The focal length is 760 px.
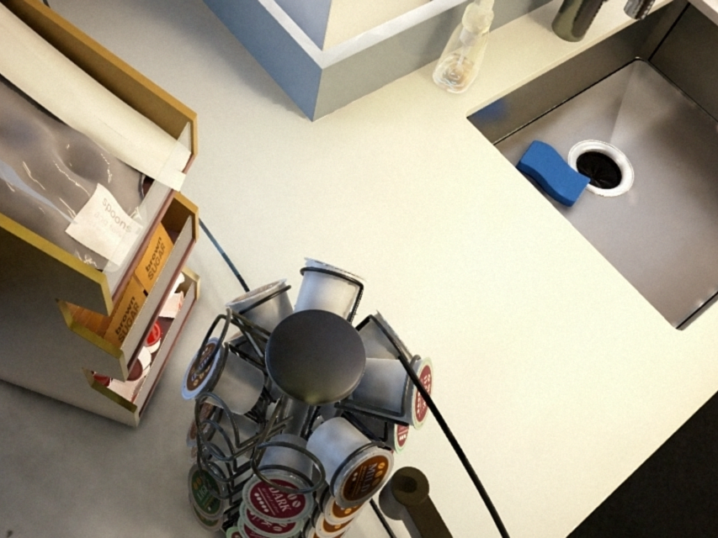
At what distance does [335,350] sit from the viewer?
0.501m

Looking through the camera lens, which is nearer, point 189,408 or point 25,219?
point 25,219

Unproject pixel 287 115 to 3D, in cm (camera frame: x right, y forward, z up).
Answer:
(-9.7, 103.5, 20.9)

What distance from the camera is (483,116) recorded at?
3.800 feet

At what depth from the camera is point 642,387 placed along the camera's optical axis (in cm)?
92.3

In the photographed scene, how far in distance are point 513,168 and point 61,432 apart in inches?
26.20

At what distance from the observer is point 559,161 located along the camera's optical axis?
4.218ft

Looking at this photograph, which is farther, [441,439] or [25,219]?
[441,439]

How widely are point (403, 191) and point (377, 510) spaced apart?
0.425m

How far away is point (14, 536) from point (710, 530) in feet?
5.182

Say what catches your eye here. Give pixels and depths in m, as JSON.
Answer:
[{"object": "wooden organizer shelf", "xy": [25, 315], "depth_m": 0.613}, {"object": "clear bottle", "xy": [468, 32], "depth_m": 1.029}, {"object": "black pod rack", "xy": [326, 355], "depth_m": 0.497}, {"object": "long paper packet", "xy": [0, 46], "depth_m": 0.534}]

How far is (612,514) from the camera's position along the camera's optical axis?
174.0 cm

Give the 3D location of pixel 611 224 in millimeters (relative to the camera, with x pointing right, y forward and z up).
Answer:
(417, 1264, 74)

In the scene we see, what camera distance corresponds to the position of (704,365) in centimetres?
95.4

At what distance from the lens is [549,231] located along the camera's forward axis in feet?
3.329

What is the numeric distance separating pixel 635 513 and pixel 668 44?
1032mm

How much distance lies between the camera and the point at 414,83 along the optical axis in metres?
1.104

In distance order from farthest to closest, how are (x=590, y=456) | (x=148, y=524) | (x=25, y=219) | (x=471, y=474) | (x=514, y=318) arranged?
(x=514, y=318)
(x=590, y=456)
(x=148, y=524)
(x=25, y=219)
(x=471, y=474)
